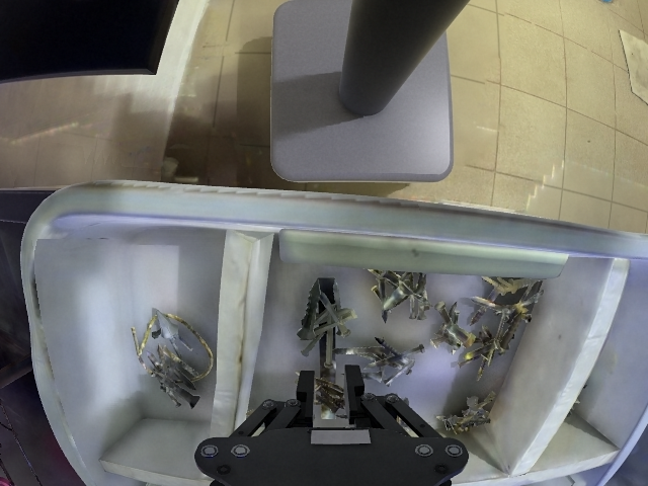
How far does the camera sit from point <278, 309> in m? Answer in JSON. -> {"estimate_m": 0.171}
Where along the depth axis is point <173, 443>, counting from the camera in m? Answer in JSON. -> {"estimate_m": 0.167}
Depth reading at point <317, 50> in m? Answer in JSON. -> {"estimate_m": 0.753}
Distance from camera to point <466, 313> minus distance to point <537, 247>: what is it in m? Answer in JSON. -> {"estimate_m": 0.066}
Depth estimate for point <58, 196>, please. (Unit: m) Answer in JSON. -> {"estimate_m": 0.099}
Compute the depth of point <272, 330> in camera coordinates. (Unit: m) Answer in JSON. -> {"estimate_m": 0.174}
